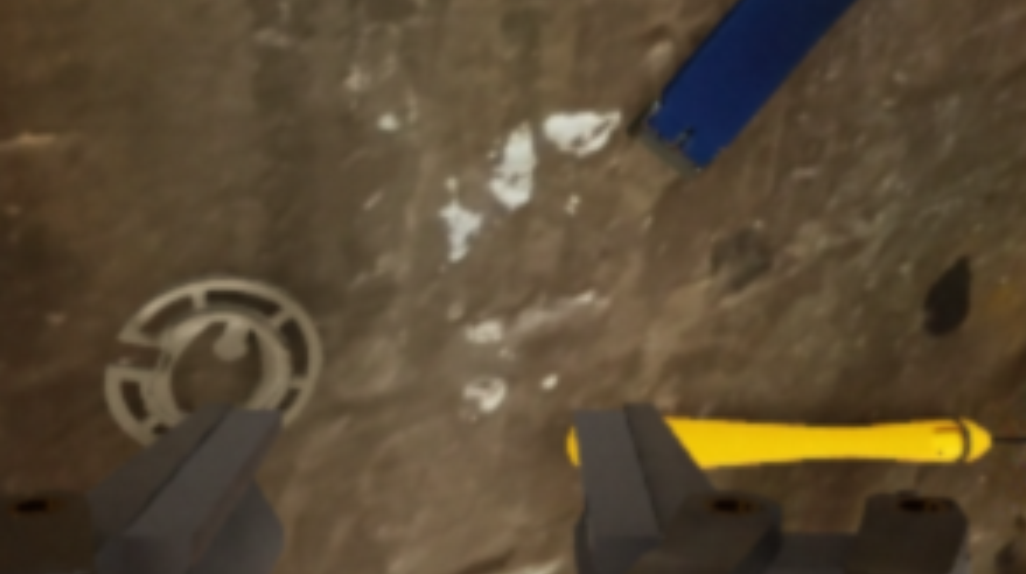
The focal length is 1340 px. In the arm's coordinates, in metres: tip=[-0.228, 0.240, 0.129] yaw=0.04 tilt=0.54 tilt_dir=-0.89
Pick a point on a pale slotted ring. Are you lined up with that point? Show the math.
Pale slotted ring: at (281, 379)
Spot straight below the gripper: (375, 352)
Offset right in the picture ≈ -0.017 m
Offset up in the picture ≈ 0.001 m
Picture right, in the arm's axes = (cos(yaw), sin(yaw)) = (cos(0.04), sin(0.04)) = (0.999, 0.040)
Picture up, in the arm's axes = (-sin(yaw), cos(yaw)) = (-0.040, 0.999)
Move = offset right × picture right + offset up × picture up = -0.017 × (0.999, 0.040) + 0.001 × (-0.040, 0.999) = (-0.017, 0.000) m
New position = tip + move = (-0.228, 0.240) + (-0.017, 0.000) = (-0.245, 0.240) m
Distance to move = √((-0.017)² + 0.000²) = 0.017 m
Lined up (within 0.02 m)? 0.017 < 0.02, so yes
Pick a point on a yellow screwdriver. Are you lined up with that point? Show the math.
Yellow screwdriver: at (705, 435)
Spot straight below the gripper: (375, 352)
Offset right in the picture ≈ 0.062 m
Offset up in the picture ≈ -0.030 m
Picture right, in the arm's axes = (cos(yaw), sin(yaw)) = (cos(0.04), sin(0.04)) = (0.999, 0.040)
Picture up, in the arm's axes = (-sin(yaw), cos(yaw)) = (-0.040, 0.999)
Move = offset right × picture right + offset up × picture up = 0.062 × (0.999, 0.040) + (-0.030) × (-0.040, 0.999) = (0.063, -0.027) m
New position = tip + move = (-0.228, 0.240) + (0.063, -0.027) = (-0.165, 0.213) m
Distance to move = √(0.063² + (-0.027)²) = 0.069 m
Lined up (within 0.02 m)? 0.069 ≥ 0.02, so no
